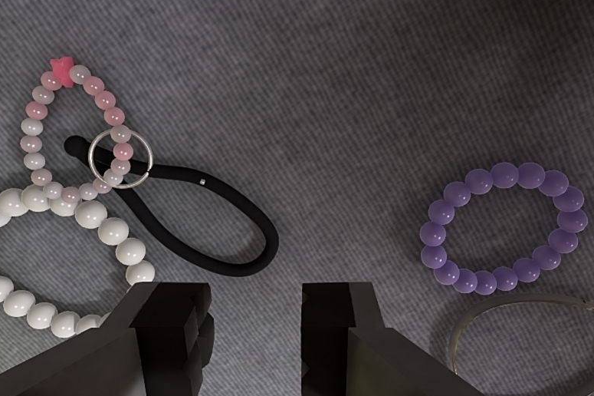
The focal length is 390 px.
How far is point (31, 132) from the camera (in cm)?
14.1
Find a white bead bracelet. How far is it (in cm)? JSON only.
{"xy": [1, 292], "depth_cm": 16.2}
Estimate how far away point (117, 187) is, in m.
0.147
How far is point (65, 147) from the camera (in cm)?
14.4
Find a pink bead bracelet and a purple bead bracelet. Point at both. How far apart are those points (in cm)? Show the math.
Pink bead bracelet: pixel (116, 173), depth ≈ 14.2 cm
Purple bead bracelet: pixel (526, 176), depth ≈ 13.9 cm
Difference across the image ≈ 14.8 cm
Depth difference = 14.2 - 13.9 = 0.3 cm
Total distance = √(difference across the image² + depth difference²) = √(14.8² + 0.3²) = 14.8 cm
